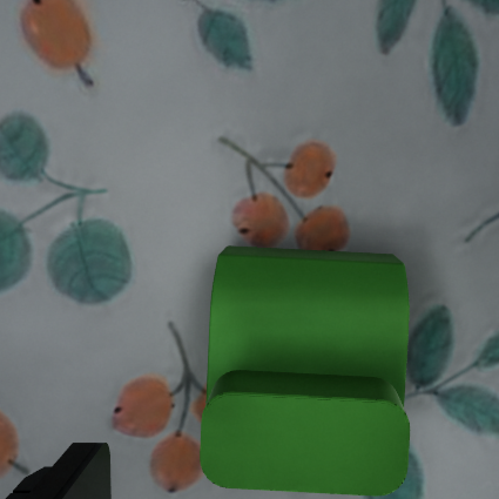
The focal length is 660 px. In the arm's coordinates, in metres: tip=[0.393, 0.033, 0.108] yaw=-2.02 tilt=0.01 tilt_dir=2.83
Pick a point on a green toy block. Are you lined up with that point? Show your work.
Green toy block: pixel (291, 396)
Going straight down, the gripper lands at: (307, 413)
Offset right in the image ~ -0.004 m
Offset up in the image ~ 0.005 m
Image right, in the arm's axes = (cos(yaw), sin(yaw)) = (cos(-2.02), sin(-2.02)) = (-0.434, -0.901)
Image up, in the arm's axes = (-sin(yaw), cos(yaw)) = (0.901, -0.434)
Move = offset right * image right + offset up * image up = -0.004 * (-0.434, -0.901) + 0.005 * (0.901, -0.434) = (0.006, 0.001) m
Target = tip + move = (0.393, 0.033) + (0.006, 0.001) = (0.399, 0.034) m
Distance to move = sqrt(0.006**2 + 0.001**2) = 0.006 m
Lined up (within 0.02 m)? 0.006 < 0.02, so yes
